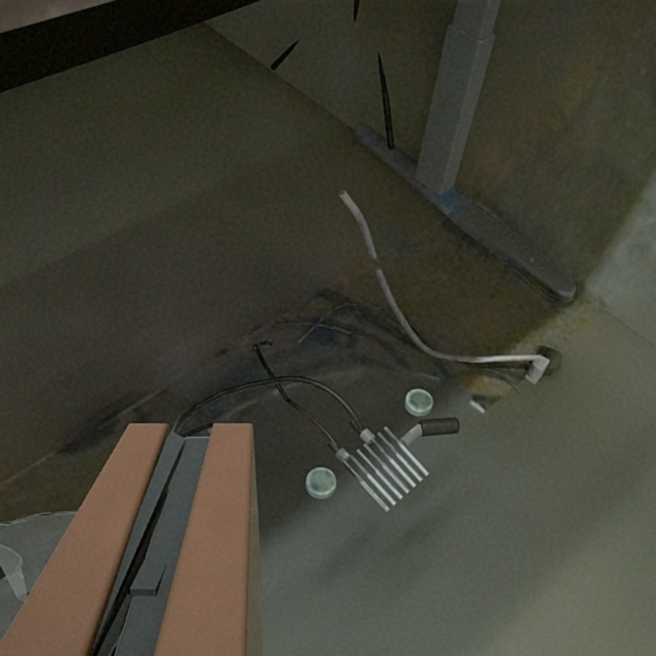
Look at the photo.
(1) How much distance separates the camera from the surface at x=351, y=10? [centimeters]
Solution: 153.6 centimeters
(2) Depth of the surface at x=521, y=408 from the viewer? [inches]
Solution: 48.3 inches
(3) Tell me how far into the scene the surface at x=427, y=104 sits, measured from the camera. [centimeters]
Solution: 149.3 centimeters
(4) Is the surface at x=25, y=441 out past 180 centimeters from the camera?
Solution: no
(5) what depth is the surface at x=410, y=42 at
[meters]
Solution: 1.450 meters
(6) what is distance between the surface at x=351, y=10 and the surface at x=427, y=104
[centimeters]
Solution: 27.6 centimeters
